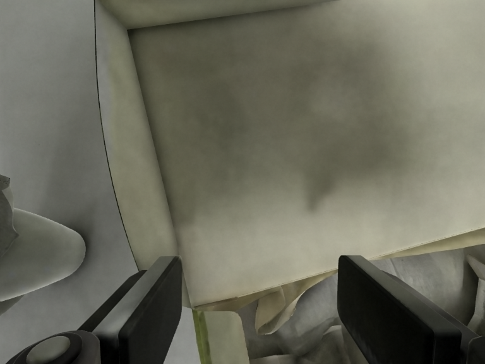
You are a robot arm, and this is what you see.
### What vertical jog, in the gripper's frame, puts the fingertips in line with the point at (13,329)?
4.5 in down

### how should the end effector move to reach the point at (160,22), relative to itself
1.7 in to the left, then 4.1 in up, then 1.3 in forward

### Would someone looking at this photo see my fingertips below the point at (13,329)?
no

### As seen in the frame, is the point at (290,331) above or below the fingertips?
below

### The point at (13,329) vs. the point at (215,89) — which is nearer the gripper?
the point at (215,89)

